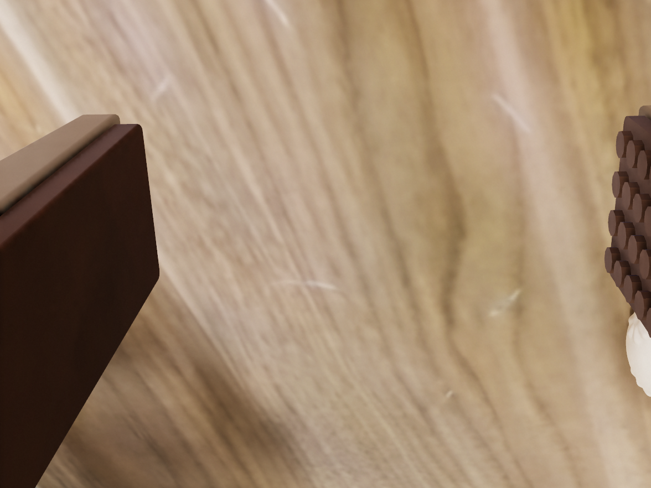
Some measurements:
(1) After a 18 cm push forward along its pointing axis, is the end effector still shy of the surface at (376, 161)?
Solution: No.
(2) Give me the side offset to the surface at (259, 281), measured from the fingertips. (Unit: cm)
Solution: 3.3 cm left.
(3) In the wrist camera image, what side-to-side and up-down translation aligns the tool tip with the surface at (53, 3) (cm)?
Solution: 7.3 cm left / 1.4 cm up.
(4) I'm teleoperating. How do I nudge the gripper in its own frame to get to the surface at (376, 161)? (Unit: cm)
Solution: 0.1 cm right / 2.5 cm down / 9.6 cm forward.
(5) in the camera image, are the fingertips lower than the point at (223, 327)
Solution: No.
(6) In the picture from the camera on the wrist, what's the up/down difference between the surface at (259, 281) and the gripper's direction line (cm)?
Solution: 6.7 cm down.
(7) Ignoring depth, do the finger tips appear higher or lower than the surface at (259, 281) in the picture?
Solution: Higher.
